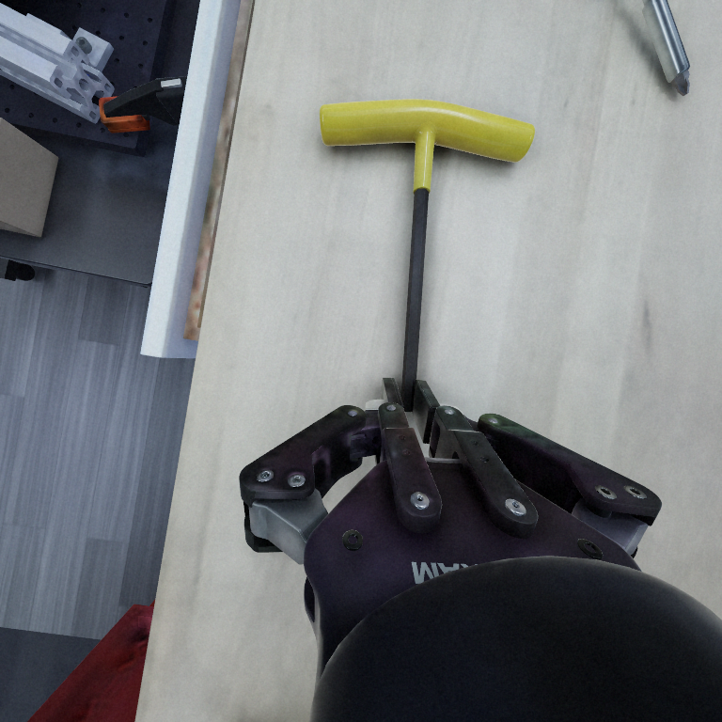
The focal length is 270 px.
Less than 0.33 m between the lens and the yellow wrench at (x=443, y=129)? True or false?
=> true
How far back from the lens is the point at (x=161, y=609), in metres? Use a full sentence.
=> The distance between the lens and the point at (x=161, y=609) is 0.171 m.
I need the actual distance from the yellow wrench at (x=443, y=129) to the point at (x=547, y=506), not the on-screen one. Report lengths in metres. Use a full sentence.
=> The yellow wrench at (x=443, y=129) and the point at (x=547, y=506) sit about 0.199 m from each other.
Pick the farther one: the point at (x=383, y=567) or the point at (x=223, y=233). Use a full sentence.
=> Between the point at (x=383, y=567) and the point at (x=223, y=233), the greater distance from the camera belongs to the point at (x=223, y=233).
Tell me the distance from the viewpoint to the point at (x=340, y=170). Report lengths in metres. Use a full sentence.
=> The point at (x=340, y=170) has a depth from the camera of 0.176 m.
How far away does the point at (x=547, y=506) sit from the point where this was shot, in metres? Use a full sentence.
=> The depth of the point at (x=547, y=506) is 0.081 m.
ok so the point at (x=489, y=273) and the point at (x=184, y=149), which one is further away from the camera in this shot
Use a full sentence.
=> Between the point at (x=489, y=273) and the point at (x=184, y=149), the greater distance from the camera belongs to the point at (x=184, y=149).
Any idea how far the point at (x=340, y=170) is from the point at (x=383, y=567), in metres? Use a full sentence.
=> In the real scene, the point at (x=340, y=170) and the point at (x=383, y=567) are separated by 0.206 m, point to point.
